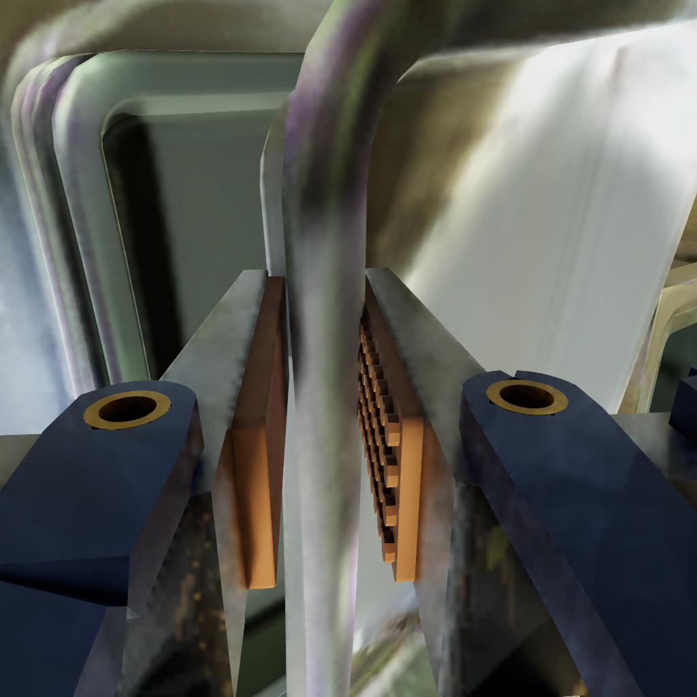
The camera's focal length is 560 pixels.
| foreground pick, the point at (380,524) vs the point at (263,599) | The point at (380,524). |
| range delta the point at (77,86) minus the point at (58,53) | -7 centimetres. |
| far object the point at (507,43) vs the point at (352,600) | The point at (352,600). |
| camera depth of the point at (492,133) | 16 centimetres. |
